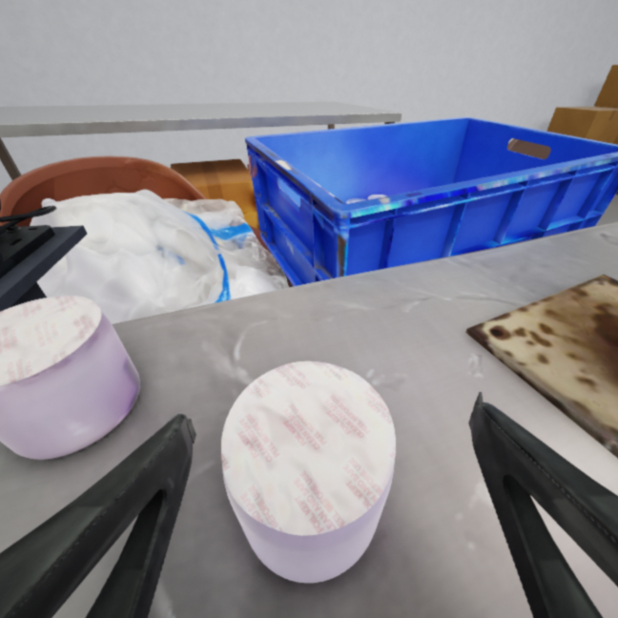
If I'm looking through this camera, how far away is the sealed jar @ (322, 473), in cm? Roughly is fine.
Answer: 10
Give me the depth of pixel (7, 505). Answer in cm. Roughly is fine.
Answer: 15
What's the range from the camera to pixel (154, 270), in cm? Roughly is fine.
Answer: 67
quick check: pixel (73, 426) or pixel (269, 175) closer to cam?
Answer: pixel (73, 426)
